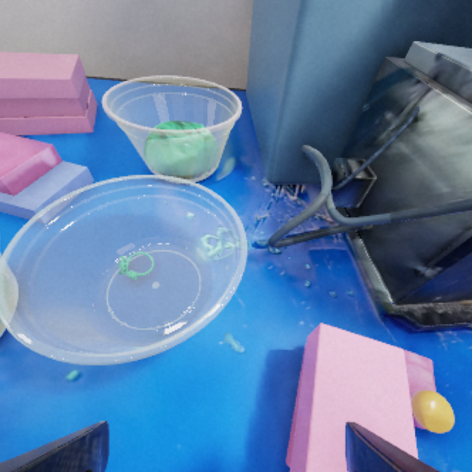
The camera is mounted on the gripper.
<question>lateral/vertical alignment correction for point (343,68)</question>
<answer>3.4 inches to the right / 8.4 inches up</answer>
<question>lateral/vertical alignment correction for the pink rectangular block at (10,125)</question>
<answer>11.2 inches to the left / 8.4 inches up</answer>
<question>lateral/vertical alignment correction for the clear tub at (158,149)</question>
<answer>3.1 inches to the left / 6.2 inches up</answer>
